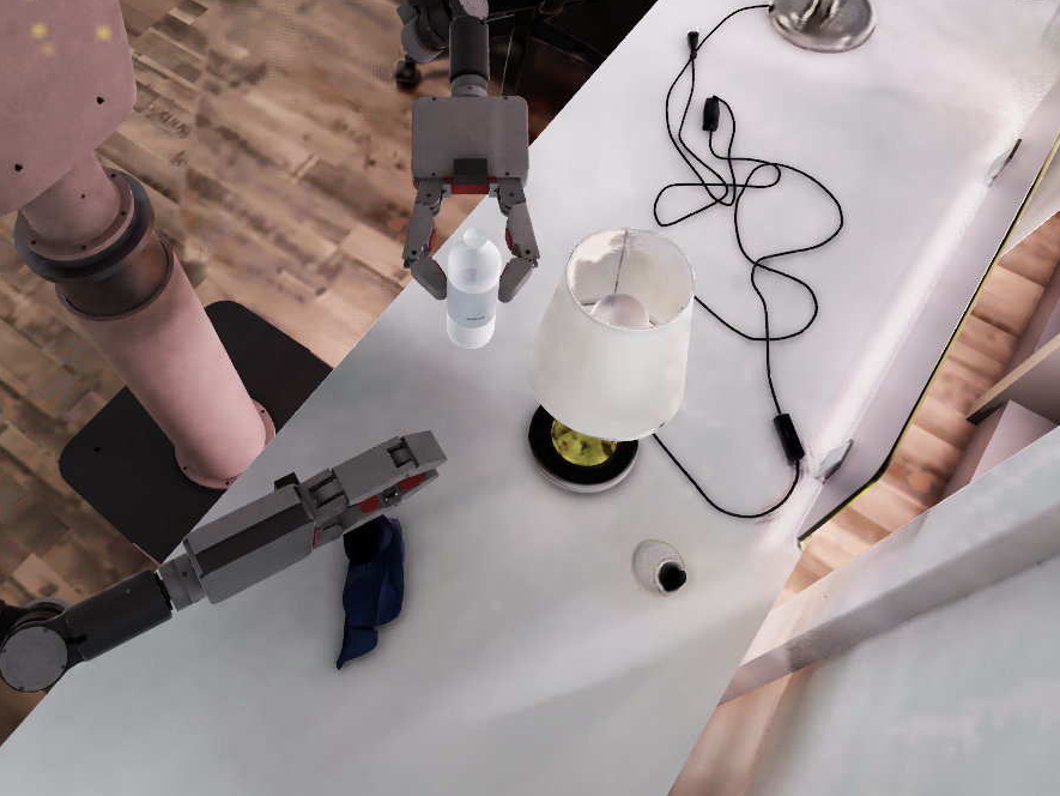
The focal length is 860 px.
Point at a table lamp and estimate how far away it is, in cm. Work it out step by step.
Pixel: (604, 397)
Edges: (528, 351), (686, 368)
Span in the image = √((686 − 528)² + (368 − 351)²) = 159 px
True span ≈ 15.7 cm
Distance = focal length × true span ÷ span in the image = 860 × 15.7 ÷ 159 = 84.9 cm
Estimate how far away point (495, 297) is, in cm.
101.3
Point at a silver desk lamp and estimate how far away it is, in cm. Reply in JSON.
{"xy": [800, 13], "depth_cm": 140.6}
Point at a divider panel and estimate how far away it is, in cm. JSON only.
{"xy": [912, 368], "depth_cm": 94.9}
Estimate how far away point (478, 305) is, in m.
1.00
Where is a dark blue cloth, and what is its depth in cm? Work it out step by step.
Pixel: (381, 536)
Edges: (343, 591), (403, 594)
Span in the image = √((403 − 343)² + (594 − 591)²) = 60 px
True span ≈ 6.8 cm
Distance = focal length × true span ÷ span in the image = 860 × 6.8 ÷ 60 = 97.5 cm
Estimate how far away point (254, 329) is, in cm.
176.8
